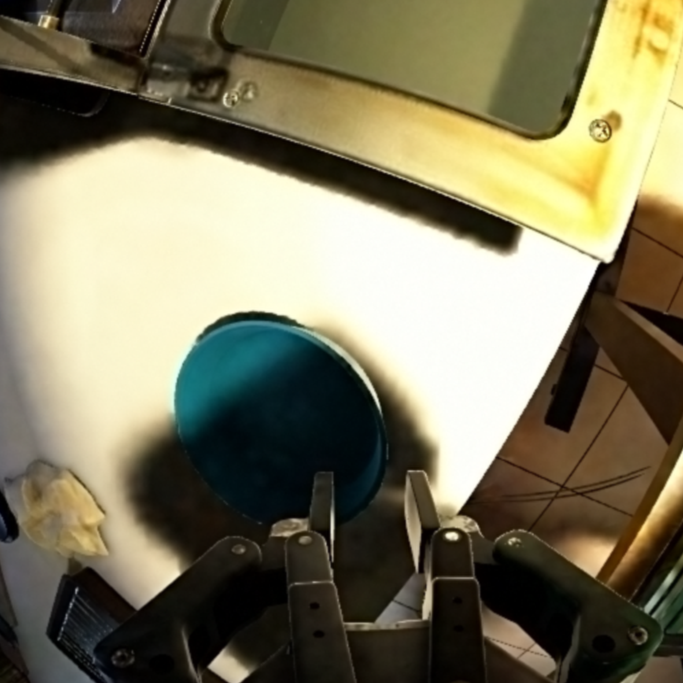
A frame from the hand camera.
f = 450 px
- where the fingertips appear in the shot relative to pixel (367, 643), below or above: Above.
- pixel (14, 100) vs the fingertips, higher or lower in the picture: Higher.
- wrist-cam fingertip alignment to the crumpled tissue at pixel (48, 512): Left 294 mm, then down 157 mm.
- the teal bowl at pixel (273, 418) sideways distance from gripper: Left 51 mm.
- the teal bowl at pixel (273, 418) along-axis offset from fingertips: 85 mm.
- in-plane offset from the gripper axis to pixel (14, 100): Left 295 mm, then up 218 mm.
